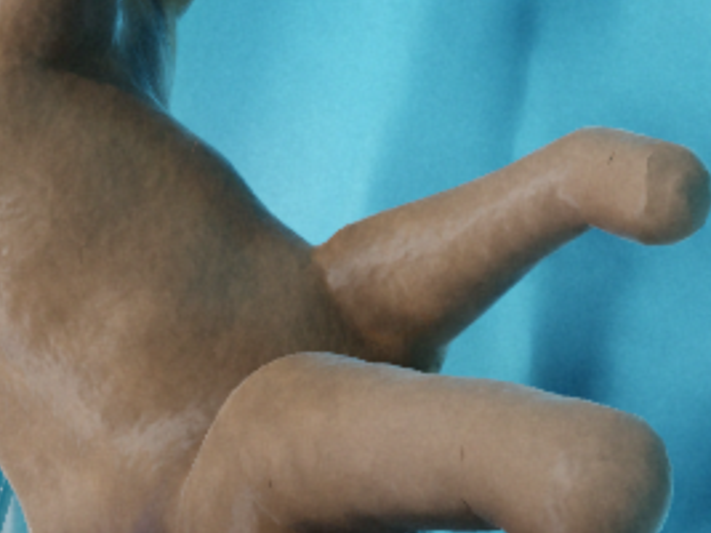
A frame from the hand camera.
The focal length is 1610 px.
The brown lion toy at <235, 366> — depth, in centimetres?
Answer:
10.9 cm.
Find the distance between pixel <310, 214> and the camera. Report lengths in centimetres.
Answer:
17.5 cm.
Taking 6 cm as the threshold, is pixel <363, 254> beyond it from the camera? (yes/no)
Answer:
Yes.
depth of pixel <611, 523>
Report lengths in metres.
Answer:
0.076 m.
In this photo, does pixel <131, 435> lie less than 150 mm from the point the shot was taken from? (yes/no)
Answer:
Yes.
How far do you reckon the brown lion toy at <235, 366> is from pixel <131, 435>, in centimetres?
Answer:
0.8 cm.
